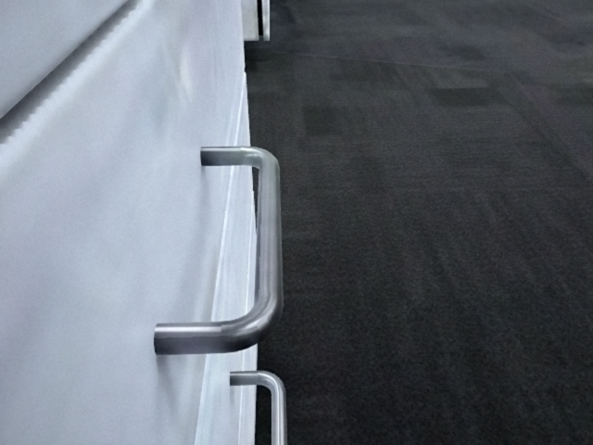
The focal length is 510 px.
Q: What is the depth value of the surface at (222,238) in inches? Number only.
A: 11.4
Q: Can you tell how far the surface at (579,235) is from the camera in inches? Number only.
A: 38.3
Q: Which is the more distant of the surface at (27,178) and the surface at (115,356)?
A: surface at (115,356)
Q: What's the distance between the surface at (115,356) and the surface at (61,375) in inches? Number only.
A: 0.9
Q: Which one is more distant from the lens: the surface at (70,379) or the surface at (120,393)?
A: surface at (120,393)
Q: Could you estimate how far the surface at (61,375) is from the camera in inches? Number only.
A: 2.9
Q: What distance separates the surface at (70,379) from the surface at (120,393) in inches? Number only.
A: 1.0
